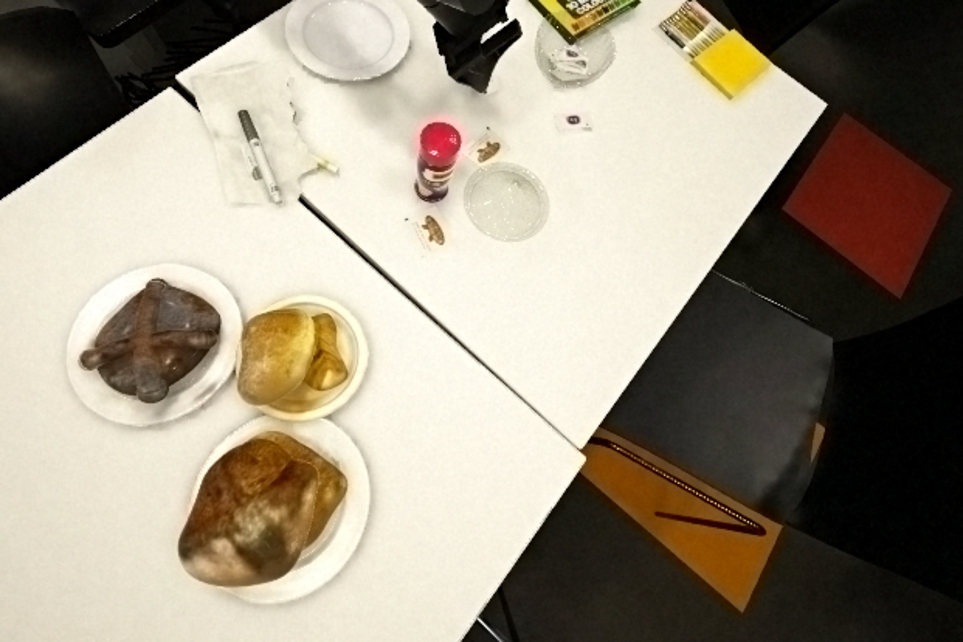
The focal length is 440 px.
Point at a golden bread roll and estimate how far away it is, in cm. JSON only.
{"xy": [259, 382], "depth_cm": 45.6}
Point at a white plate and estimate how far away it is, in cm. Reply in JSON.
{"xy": [355, 22], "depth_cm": 69.8}
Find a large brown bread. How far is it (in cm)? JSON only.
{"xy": [242, 529], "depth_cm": 38.9}
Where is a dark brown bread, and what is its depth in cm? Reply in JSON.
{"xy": [146, 337], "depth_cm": 47.9}
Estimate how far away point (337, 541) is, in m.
0.474
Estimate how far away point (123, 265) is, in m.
0.542
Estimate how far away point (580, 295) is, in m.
0.605
